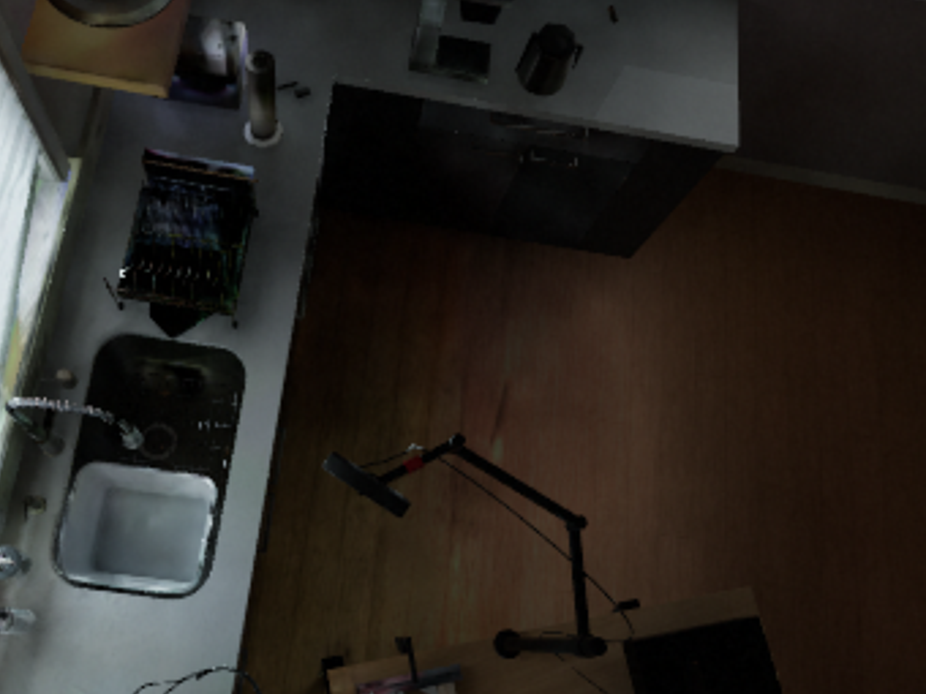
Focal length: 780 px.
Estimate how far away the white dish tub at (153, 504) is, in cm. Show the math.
True span ≈ 40.0 cm
Edge pixels: (62, 517), (209, 538)
Span in pixels = √((209 − 62)² + (538 − 517)²) = 148 px
Depth = focal length × true span ÷ span in pixels = 780 × 40.0 ÷ 148 = 210.8 cm
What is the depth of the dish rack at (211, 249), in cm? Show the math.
True span ≈ 47.0 cm
Edge pixels: (164, 331), (198, 158)
Span in pixels = √((198 − 164)² + (331 − 158)²) = 176 px
Depth = focal length × true span ÷ span in pixels = 780 × 47.0 ÷ 176 = 208.3 cm
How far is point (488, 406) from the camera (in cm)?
311.5
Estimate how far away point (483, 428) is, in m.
3.088
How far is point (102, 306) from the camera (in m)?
2.105
